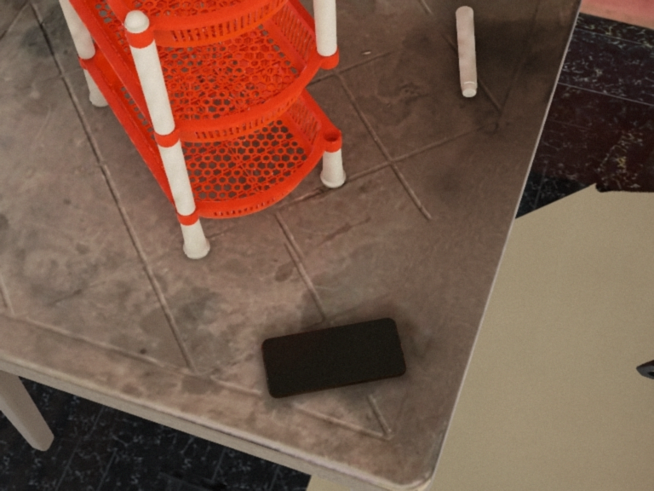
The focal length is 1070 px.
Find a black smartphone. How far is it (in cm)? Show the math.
Pixel: (285, 378)
Endpoints: (264, 370), (401, 345)
Size in pixels = √((401 − 264)² + (370 − 345)²) = 139 px
Real size ≈ 16.3 cm
Depth = focal length × real size ÷ size in pixels = 1070 × 16.3 ÷ 139 = 125.5 cm
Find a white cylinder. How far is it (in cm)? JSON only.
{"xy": [467, 15], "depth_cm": 149.9}
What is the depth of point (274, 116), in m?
1.193
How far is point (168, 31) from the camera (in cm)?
102.4
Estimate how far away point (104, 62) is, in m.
1.412
